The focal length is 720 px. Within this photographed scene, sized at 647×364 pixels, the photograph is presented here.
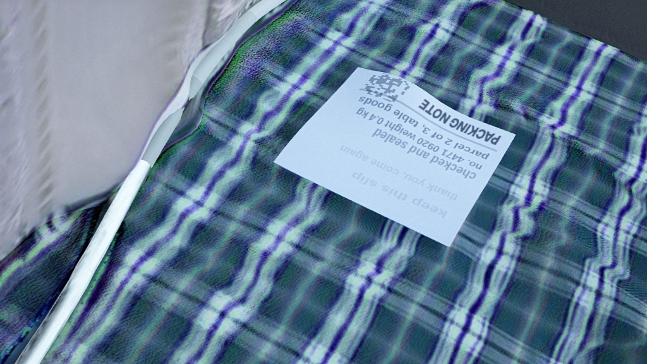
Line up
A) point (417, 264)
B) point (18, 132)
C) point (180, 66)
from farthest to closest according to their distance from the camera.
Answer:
point (180, 66)
point (417, 264)
point (18, 132)

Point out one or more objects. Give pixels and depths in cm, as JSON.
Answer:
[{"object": "white paper slip", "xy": [386, 120], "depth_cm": 32.0}, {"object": "white cord", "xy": [127, 189], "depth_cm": 27.5}]

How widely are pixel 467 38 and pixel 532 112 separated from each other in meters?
0.061

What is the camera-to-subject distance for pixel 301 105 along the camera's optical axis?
1.079 feet

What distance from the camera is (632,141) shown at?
33.1 centimetres

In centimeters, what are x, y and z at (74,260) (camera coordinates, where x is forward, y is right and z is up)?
(26.5, -9.1, -2.9)

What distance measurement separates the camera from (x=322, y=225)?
0.938 feet

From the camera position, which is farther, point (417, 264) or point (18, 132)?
point (417, 264)

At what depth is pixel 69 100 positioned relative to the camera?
0.248 m

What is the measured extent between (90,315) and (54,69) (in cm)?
8.5

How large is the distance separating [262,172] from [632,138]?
0.559 ft

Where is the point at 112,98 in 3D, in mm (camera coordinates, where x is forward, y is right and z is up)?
(266, -78, 30)

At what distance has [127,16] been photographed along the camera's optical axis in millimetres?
260

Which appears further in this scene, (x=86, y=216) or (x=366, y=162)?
(x=366, y=162)

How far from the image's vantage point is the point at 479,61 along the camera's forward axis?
36.1cm

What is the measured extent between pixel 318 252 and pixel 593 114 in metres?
0.157

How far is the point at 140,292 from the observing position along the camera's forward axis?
259 mm

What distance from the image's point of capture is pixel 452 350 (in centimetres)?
25.3
